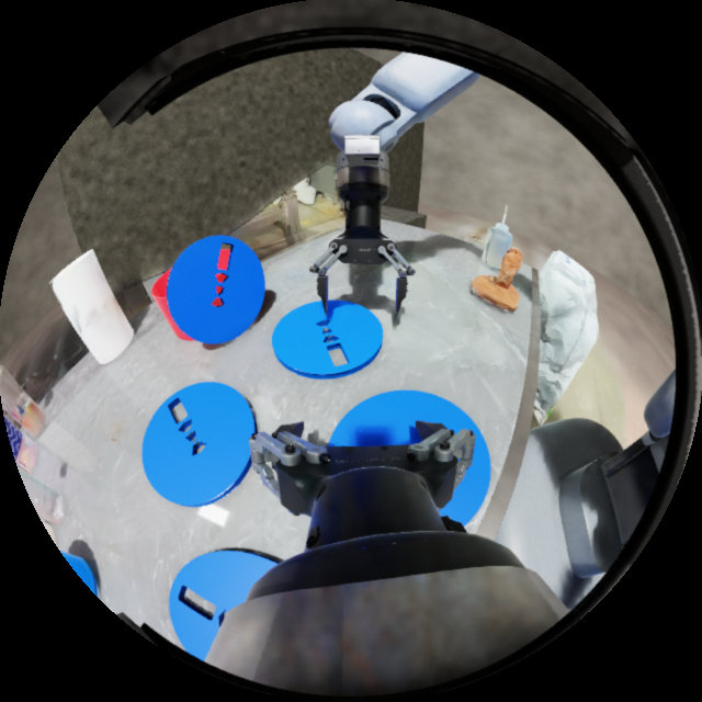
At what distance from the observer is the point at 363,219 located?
28.6 cm

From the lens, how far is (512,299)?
1.399ft

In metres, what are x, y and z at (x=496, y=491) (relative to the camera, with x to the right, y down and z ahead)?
(0.164, 0.159, 0.208)

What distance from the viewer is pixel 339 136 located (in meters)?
0.24

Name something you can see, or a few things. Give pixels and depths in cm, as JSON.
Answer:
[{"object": "white paper roll", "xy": [97, 325], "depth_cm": 29.7}, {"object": "white squeeze bottle", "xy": [495, 252], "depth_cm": 57.6}]

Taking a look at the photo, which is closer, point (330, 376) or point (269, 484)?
point (269, 484)

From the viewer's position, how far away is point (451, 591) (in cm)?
1.8

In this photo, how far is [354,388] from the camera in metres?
0.32

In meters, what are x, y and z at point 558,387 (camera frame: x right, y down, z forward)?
(0.777, 0.137, 0.671)

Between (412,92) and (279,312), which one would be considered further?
(279,312)

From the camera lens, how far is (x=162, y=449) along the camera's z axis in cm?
22.9

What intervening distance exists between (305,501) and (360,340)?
289mm

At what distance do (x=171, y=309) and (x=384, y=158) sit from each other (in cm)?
36.7

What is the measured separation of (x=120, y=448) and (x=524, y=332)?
0.74 m

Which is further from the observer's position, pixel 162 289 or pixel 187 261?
pixel 162 289

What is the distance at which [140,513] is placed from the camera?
17.2 cm

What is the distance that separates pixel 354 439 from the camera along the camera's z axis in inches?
9.58

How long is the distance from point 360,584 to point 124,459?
402 millimetres
